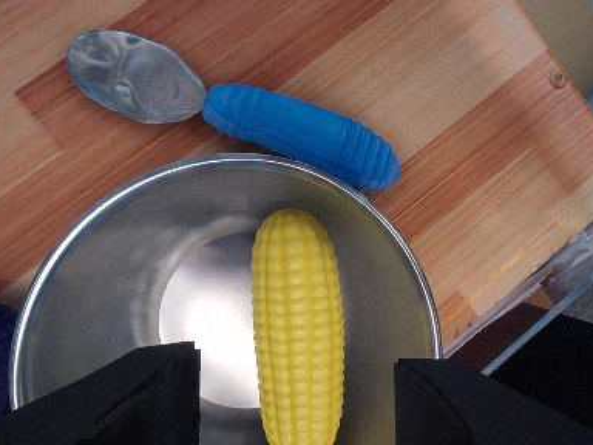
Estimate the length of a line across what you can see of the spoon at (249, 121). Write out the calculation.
Real size: about 13.4 cm
Edges: (68, 50), (398, 180)
Apparent size = sqrt((398 - 68)^2 + (180 - 50)^2) = 355 px
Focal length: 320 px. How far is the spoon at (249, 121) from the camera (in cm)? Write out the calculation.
Distance from the camera = focal length * real size / apparent size = 320 * 13.4 / 355 = 12.1 cm
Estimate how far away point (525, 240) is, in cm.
14.6
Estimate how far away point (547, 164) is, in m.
0.15
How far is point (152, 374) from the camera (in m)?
0.05
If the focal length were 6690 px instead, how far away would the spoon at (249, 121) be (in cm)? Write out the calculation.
Distance from the camera = focal length * real size / apparent size = 6690 * 13.4 / 355 = 252.5 cm
